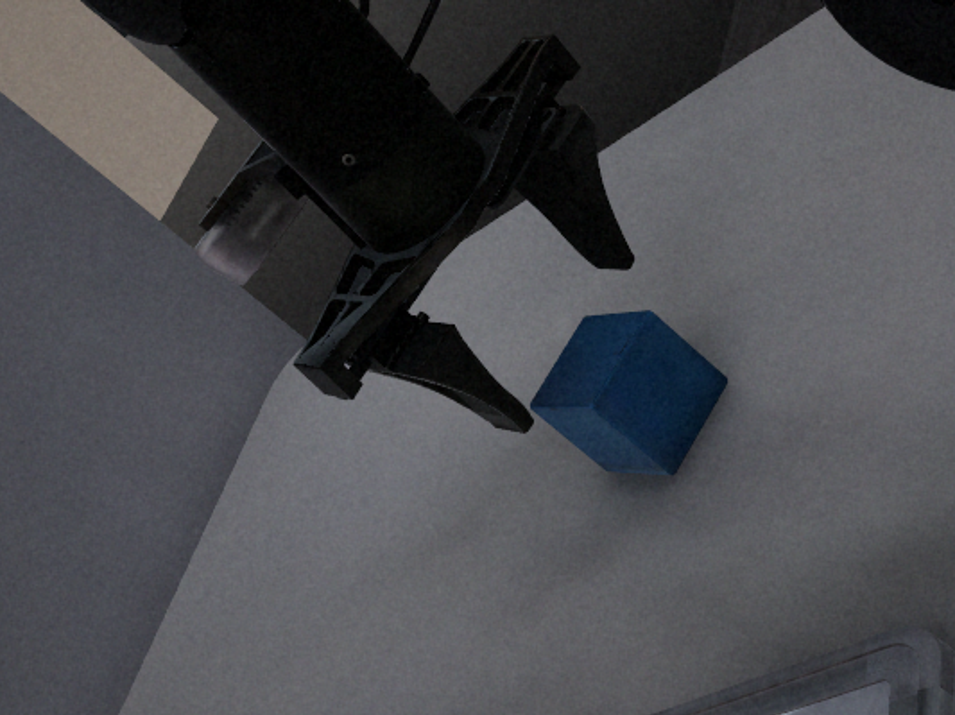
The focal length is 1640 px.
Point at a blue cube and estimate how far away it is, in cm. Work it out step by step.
Position in the image: (613, 402)
Edges: (562, 349), (698, 434)
Span in pixels = √((698 - 562)² + (434 - 349)²) = 160 px
True span ≈ 6.9 cm
Depth = focal length · true span / span in pixels = 1640 · 6.9 / 160 = 70.7 cm
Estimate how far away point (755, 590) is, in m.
0.578
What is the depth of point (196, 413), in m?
1.096
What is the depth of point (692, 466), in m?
0.661
